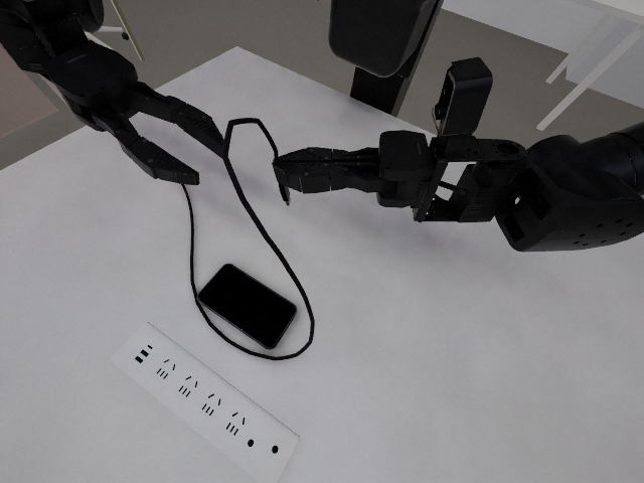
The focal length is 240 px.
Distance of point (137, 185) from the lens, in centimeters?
48.5 centimetres.
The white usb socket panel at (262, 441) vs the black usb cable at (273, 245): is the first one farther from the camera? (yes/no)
Yes.
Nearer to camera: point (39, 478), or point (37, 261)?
Point (39, 478).
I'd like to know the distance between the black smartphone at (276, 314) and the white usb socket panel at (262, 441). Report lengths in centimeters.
16.2 centimetres.
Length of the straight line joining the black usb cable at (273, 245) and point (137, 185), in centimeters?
43.9 centimetres.
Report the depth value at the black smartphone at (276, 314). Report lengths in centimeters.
38.0 centimetres.
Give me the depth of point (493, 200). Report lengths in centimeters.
27.5 centimetres.
